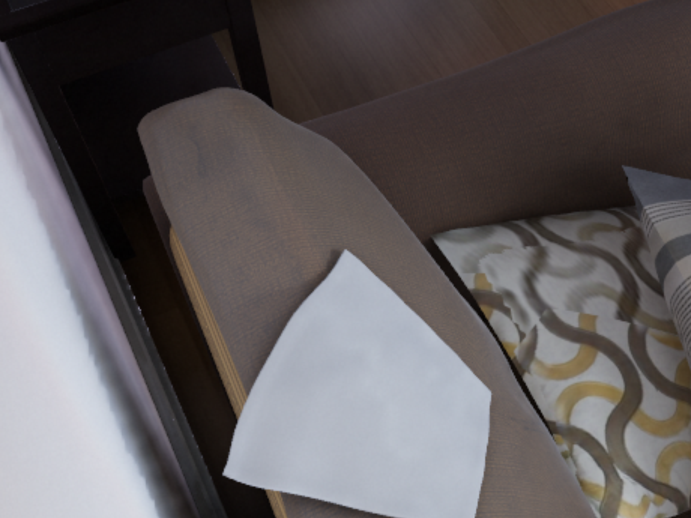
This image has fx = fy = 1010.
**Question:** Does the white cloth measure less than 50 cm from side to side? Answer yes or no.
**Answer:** Yes

